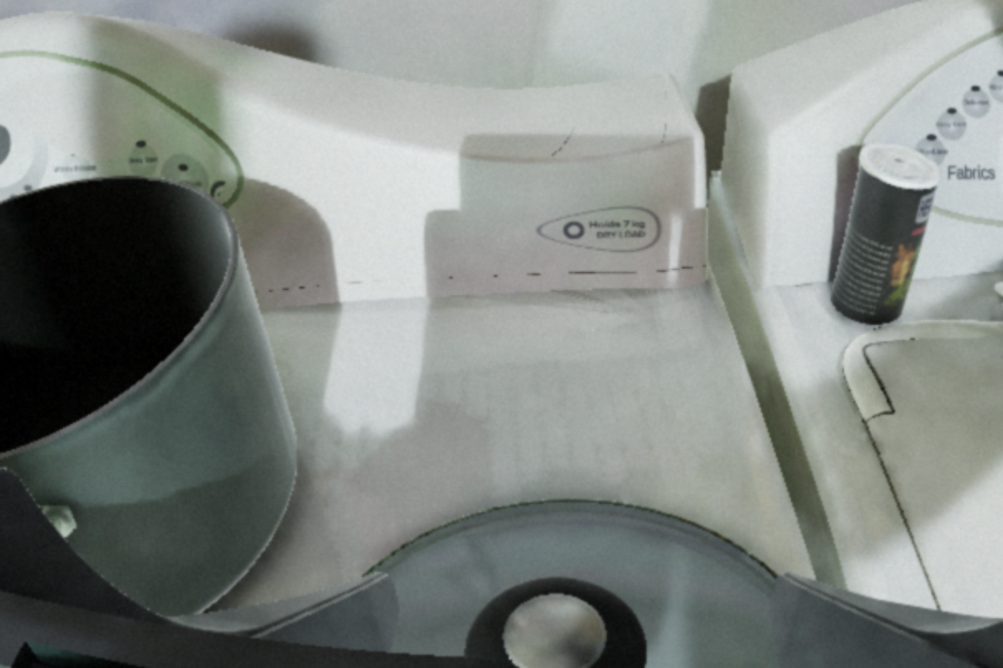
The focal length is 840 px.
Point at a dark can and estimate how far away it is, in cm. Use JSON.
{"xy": [902, 194], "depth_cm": 37.8}
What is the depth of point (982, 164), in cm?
45.4
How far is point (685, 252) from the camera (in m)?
0.463
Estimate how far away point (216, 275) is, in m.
0.353
